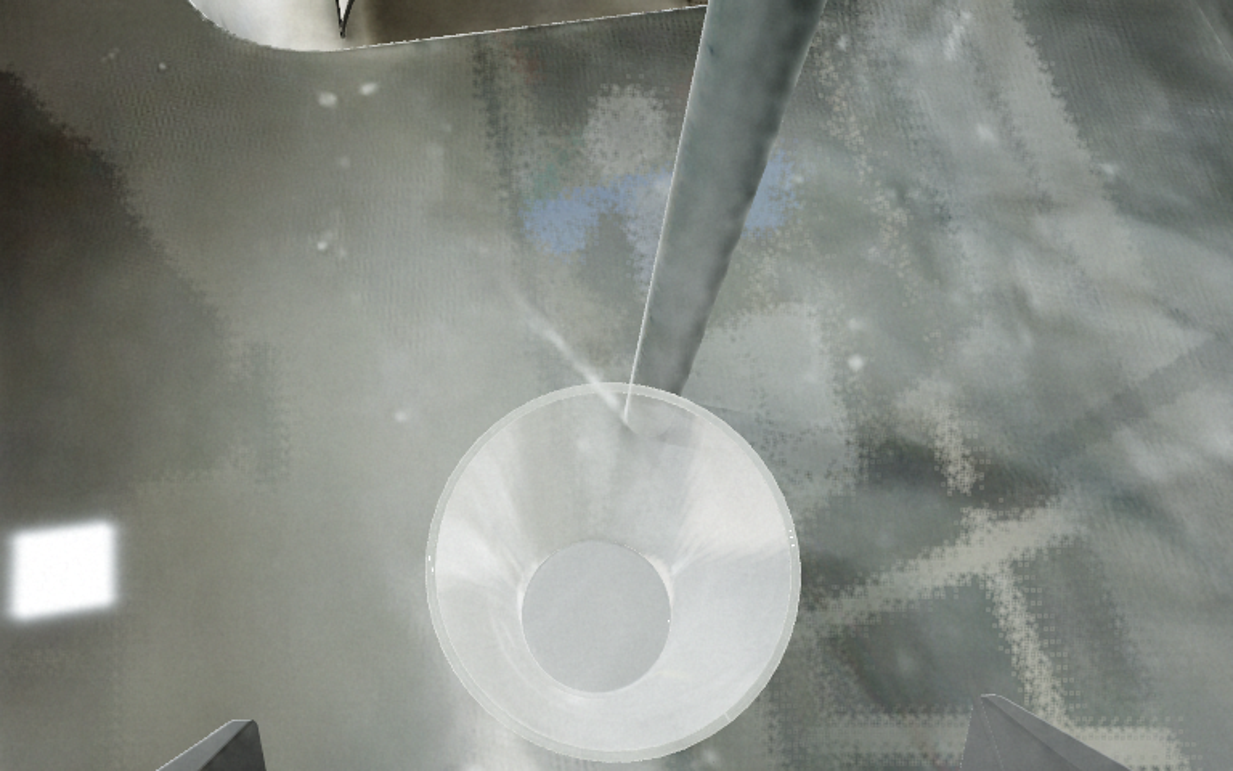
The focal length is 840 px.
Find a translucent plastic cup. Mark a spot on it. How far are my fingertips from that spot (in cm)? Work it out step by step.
Where the fingertips would meet: at (616, 748), depth ≈ 10.5 cm
Translucent plastic cup: at (596, 567), depth ≈ 24.7 cm
Forward = object depth − fingertip depth = 24.7 − 10.5 = 14.2 cm
Right of the fingertips ≈ -0.6 cm
Down from the fingertips ≈ 0.8 cm
Total distance = √(forward² + right² + down²) = √(14.2² + (-0.6)² + 0.8²) = 14.2 cm
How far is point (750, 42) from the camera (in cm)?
11.3
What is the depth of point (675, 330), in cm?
19.4
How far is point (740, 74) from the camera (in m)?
0.119
